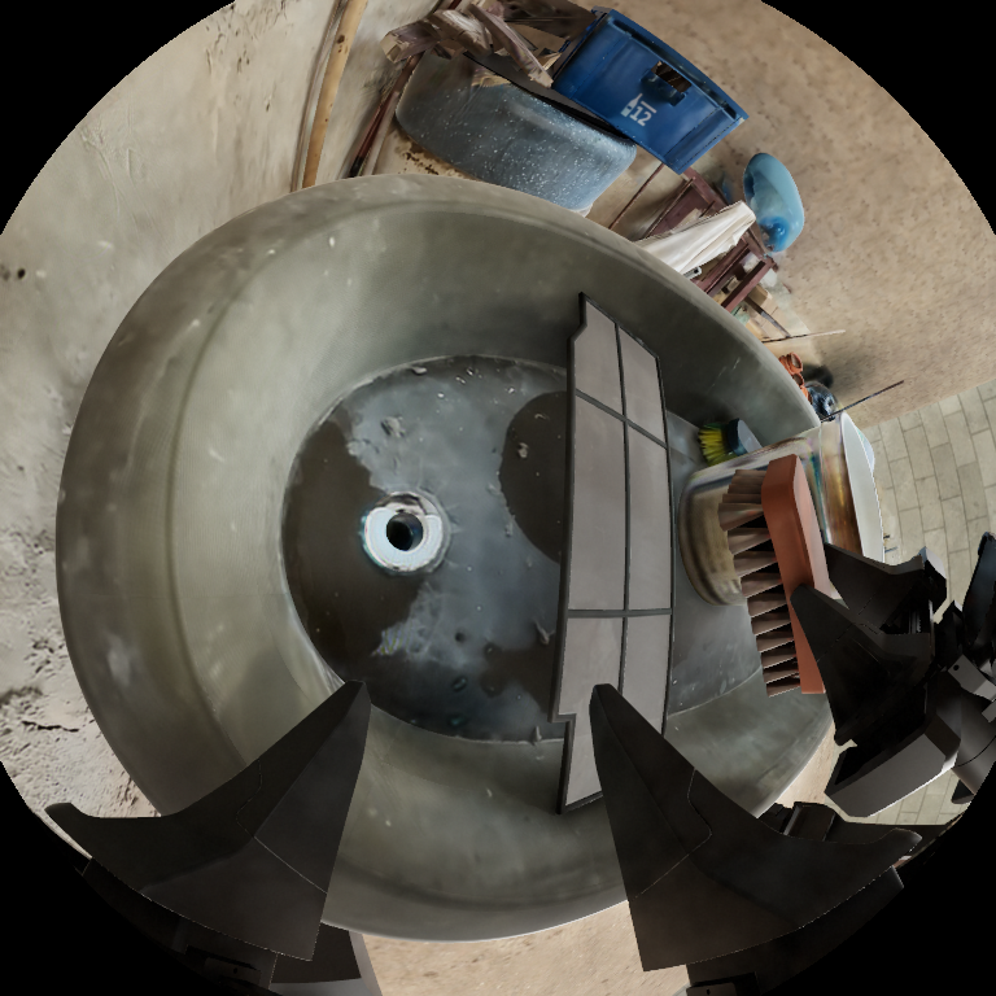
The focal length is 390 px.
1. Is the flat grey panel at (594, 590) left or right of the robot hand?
Hmm, right.
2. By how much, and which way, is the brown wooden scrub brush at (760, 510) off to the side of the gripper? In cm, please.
For the brown wooden scrub brush at (760, 510): 12.8 cm right.
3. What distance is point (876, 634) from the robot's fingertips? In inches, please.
The fingertips are 6.7 in from point (876, 634).
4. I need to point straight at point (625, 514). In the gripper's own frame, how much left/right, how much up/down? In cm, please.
The in-plane displacement from the gripper axis to point (625, 514) amounts to 9.7 cm right and 2.4 cm down.
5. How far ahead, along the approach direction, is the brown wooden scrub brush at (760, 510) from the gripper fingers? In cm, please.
7.6 cm ahead.
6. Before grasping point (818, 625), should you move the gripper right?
yes
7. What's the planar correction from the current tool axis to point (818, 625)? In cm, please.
To center point (818, 625) on the tool axis, the gripper moves 15.3 cm right and 2.2 cm down.
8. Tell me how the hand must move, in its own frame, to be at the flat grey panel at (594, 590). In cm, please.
Using the gripper's own axes, the move from the fingertips to the flat grey panel at (594, 590) is 6.6 cm right, 5.8 cm down and 13.9 cm forward.
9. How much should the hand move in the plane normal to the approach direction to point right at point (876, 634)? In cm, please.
The alignment correction needed for point (876, 634) in gripper coordinates is 16.9 cm right and 1.3 cm down.
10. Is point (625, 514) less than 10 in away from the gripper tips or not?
yes
